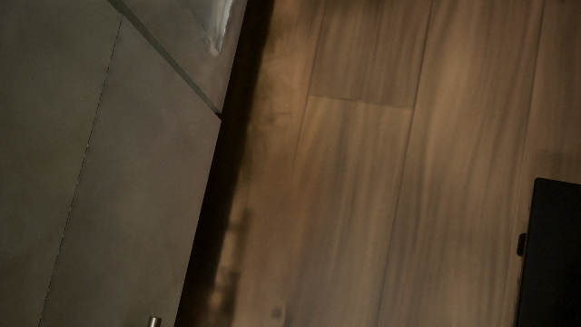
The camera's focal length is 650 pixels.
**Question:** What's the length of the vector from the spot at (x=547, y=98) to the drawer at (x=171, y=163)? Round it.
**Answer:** Approximately 21 inches

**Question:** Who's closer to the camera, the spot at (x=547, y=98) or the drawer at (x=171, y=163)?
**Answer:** The drawer at (x=171, y=163)

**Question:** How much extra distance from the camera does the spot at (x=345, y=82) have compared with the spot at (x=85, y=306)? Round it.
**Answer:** Approximately 15 inches

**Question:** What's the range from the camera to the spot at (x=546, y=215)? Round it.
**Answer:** Approximately 29 inches

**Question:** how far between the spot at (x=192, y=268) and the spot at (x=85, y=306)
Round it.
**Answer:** Approximately 15 inches

